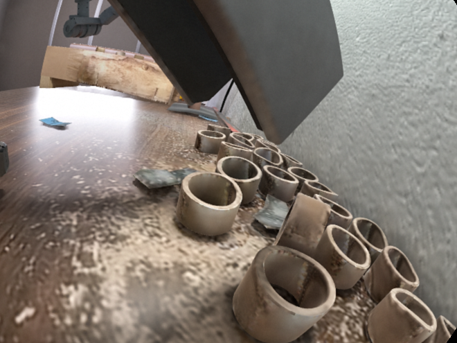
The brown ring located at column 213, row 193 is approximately 0.02 m in width.
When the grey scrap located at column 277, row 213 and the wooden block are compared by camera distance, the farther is the wooden block.
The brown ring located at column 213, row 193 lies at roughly 0.08 m from the camera.
